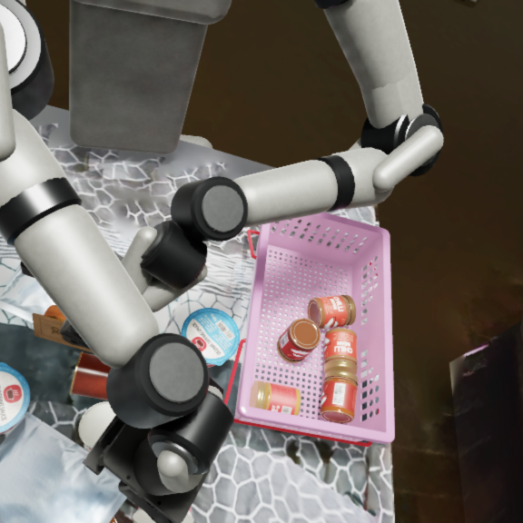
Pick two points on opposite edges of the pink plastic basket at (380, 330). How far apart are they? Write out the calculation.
True size ≈ 21.1 cm
Edges: (248, 316), (392, 335)
Size in pixels = √((392 − 248)² + (335 − 316)²) = 145 px
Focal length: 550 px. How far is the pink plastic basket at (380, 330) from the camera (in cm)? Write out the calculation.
Distance from the camera = focal length × true size / size in pixels = 550 × 21.1 / 145 = 80.0 cm
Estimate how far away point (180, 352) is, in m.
0.419
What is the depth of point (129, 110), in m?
0.805
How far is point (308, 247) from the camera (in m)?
0.910
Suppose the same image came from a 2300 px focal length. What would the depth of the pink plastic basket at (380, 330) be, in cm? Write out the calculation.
Distance from the camera = focal length × true size / size in pixels = 2300 × 21.1 / 145 = 334.7 cm
